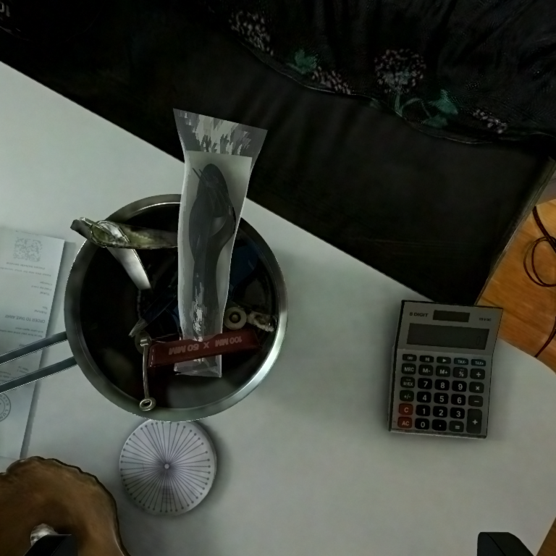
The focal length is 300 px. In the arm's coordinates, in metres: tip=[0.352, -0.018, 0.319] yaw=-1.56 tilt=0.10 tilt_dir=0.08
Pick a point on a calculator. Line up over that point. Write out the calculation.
Calculator: pixel (448, 367)
Going straight down, the gripper lands at: (279, 344)
Gap right in the image ≈ 0.176 m
Gap up in the image ≈ -0.020 m
Image right, in the arm's axes = (cos(yaw), sin(yaw)) = (cos(-1.56), sin(-1.56)) = (0.011, -1.000)
Image up, in the arm's axes = (-sin(yaw), cos(yaw)) = (1.000, 0.011)
Move = gap right × image right + gap up × image up = 0.176 × (0.011, -1.000) + (-0.020) × (1.000, 0.011) = (-0.018, -0.176) m
New position = tip + move = (0.352, -0.018) + (-0.018, -0.176) = (0.334, -0.194) m
Distance to move = √((-0.018)² + (-0.176)²) = 0.177 m
Lined up already (within 0.02 m)? 0.177 ≥ 0.02, so no
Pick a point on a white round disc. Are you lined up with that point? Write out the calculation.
White round disc: pixel (170, 470)
Going straight down, the gripper lands at: (279, 344)
Gap right in the image ≈ -0.114 m
Gap up in the image ≈ -0.132 m
Image right, in the arm's axes = (cos(yaw), sin(yaw)) = (cos(-1.56), sin(-1.56)) = (0.011, -1.000)
Image up, in the arm's axes = (-sin(yaw), cos(yaw)) = (1.000, 0.011)
Move = gap right × image right + gap up × image up = -0.114 × (0.011, -1.000) + (-0.132) × (1.000, 0.011) = (-0.133, 0.113) m
New position = tip + move = (0.352, -0.018) + (-0.133, 0.113) = (0.219, 0.095) m
Distance to move = √((-0.133)² + 0.113²) = 0.175 m
Lined up (within 0.02 m)? 0.175 ≥ 0.02, so no
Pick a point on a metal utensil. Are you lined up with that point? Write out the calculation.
Metal utensil: pixel (104, 236)
Going straight down, the gripper lands at: (279, 344)
Gap right in the image ≈ -0.128 m
Gap up in the image ≈ 0.098 m
Image right, in the arm's axes = (cos(yaw), sin(yaw)) = (cos(-1.56), sin(-1.56)) = (0.011, -1.000)
Image up, in the arm's axes = (-sin(yaw), cos(yaw)) = (1.000, 0.011)
Move = gap right × image right + gap up × image up = -0.128 × (0.011, -1.000) + 0.098 × (1.000, 0.011) = (0.097, 0.129) m
New position = tip + move = (0.352, -0.018) + (0.097, 0.129) = (0.449, 0.111) m
Distance to move = √(0.097² + 0.129²) = 0.161 m
Lined up (within 0.02 m)? 0.161 ≥ 0.02, so no
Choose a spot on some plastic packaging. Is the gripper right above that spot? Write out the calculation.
Plastic packaging: pixel (204, 222)
Going straight down, the gripper lands at: (279, 344)
Gap right in the image ≈ -0.053 m
Gap up in the image ≈ 0.108 m
Image right, in the arm's axes = (cos(yaw), sin(yaw)) = (cos(-1.56), sin(-1.56)) = (0.011, -1.000)
Image up, in the arm's axes = (-sin(yaw), cos(yaw)) = (1.000, 0.011)
Move = gap right × image right + gap up × image up = -0.053 × (0.011, -1.000) + 0.108 × (1.000, 0.011) = (0.107, 0.054) m
New position = tip + move = (0.352, -0.018) + (0.107, 0.054) = (0.459, 0.036) m
Distance to move = √(0.107² + 0.054²) = 0.120 m
Lined up (within 0.02 m)? 0.120 ≥ 0.02, so no
